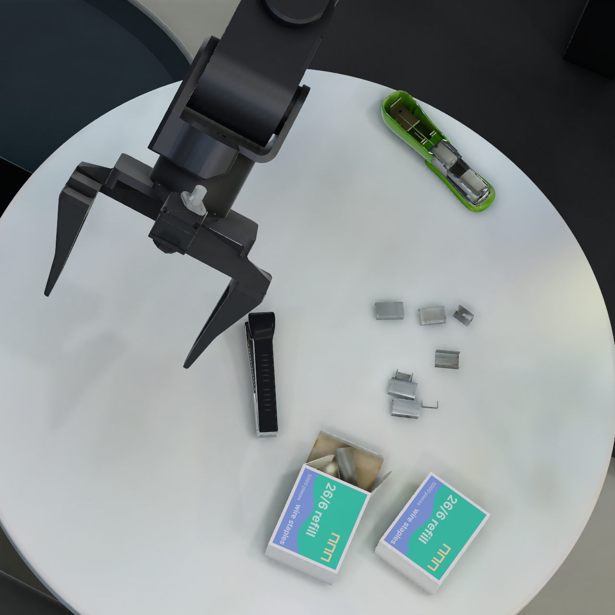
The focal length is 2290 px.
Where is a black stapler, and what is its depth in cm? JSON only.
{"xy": [262, 327], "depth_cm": 168.0}
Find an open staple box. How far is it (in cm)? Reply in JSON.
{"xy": [315, 510], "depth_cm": 163.9}
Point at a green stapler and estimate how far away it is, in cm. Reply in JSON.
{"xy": [417, 123], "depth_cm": 179.4}
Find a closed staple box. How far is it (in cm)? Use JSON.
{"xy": [436, 512], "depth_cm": 164.9}
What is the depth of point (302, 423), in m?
1.698
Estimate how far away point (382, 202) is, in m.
1.770
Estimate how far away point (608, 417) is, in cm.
172.6
